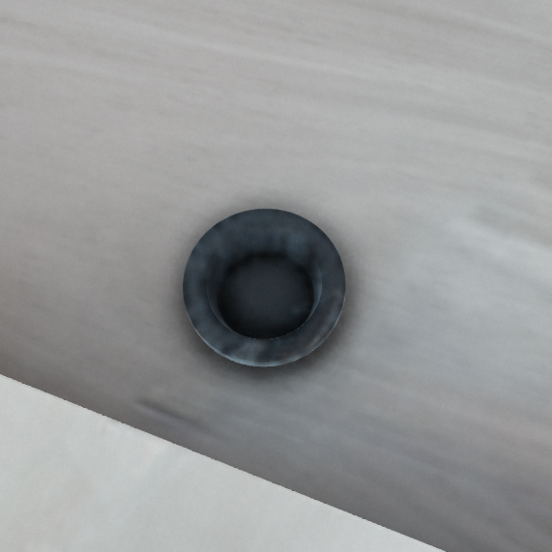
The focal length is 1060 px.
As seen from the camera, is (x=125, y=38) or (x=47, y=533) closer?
(x=47, y=533)

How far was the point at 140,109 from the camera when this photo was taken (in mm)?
294

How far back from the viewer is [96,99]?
0.295 meters

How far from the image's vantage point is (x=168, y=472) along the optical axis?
0.837 feet

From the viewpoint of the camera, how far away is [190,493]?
253 millimetres

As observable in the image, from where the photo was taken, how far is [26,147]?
0.291m

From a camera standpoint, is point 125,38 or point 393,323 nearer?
point 393,323

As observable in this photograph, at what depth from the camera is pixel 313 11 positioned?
0.993 feet

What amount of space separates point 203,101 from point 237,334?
75 mm

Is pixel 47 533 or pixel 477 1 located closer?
pixel 47 533

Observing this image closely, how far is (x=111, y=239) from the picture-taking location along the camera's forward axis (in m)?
0.281

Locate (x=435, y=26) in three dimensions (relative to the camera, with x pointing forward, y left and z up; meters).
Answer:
(0.300, -0.045, 0.071)

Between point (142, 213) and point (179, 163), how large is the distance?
1.7 centimetres

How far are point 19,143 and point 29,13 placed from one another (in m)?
0.042

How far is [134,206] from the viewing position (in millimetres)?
284

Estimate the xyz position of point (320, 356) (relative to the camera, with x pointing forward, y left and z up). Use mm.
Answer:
(268, -11, -20)

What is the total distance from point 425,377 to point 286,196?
0.200 feet
